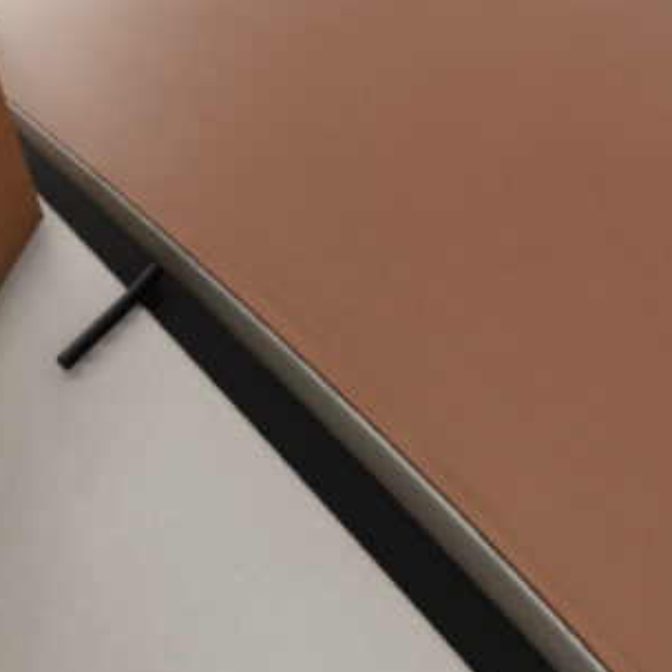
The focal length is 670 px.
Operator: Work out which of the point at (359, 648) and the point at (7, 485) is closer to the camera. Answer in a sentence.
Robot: The nearer one is the point at (359, 648).
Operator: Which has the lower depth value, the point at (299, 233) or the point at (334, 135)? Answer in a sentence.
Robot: The point at (299, 233) is nearer the lens.
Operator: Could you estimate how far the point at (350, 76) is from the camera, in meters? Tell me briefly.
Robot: Estimated at 0.30 m.
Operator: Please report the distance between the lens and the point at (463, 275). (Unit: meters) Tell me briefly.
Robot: Maybe 0.20 m.
